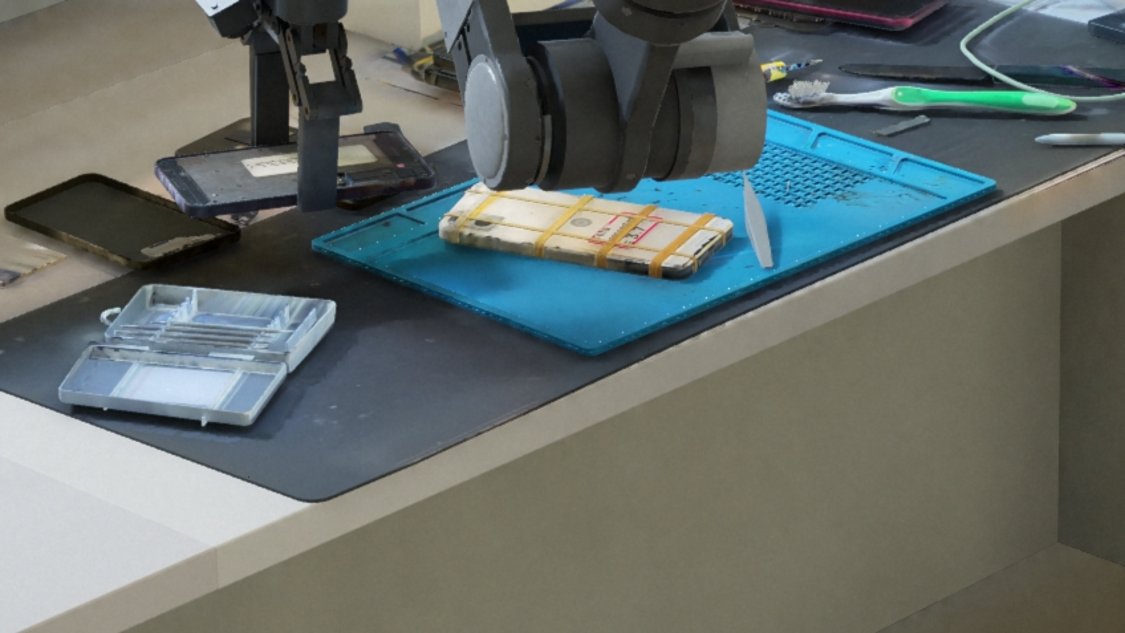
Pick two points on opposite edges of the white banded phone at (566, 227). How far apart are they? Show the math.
True size ≈ 16.3 cm
Endpoints: (451, 210), (717, 251)
Apparent size = √((717 - 451)² + (251 - 210)²) = 269 px
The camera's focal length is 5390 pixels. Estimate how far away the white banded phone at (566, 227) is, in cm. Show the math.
Distance = focal length · true size / apparent size = 5390 · 16.3 / 269 = 326.6 cm
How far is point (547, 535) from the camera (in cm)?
402.5
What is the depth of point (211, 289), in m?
3.031
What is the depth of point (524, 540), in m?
4.008
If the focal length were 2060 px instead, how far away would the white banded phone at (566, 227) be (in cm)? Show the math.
Distance = focal length · true size / apparent size = 2060 · 16.3 / 269 = 124.8 cm
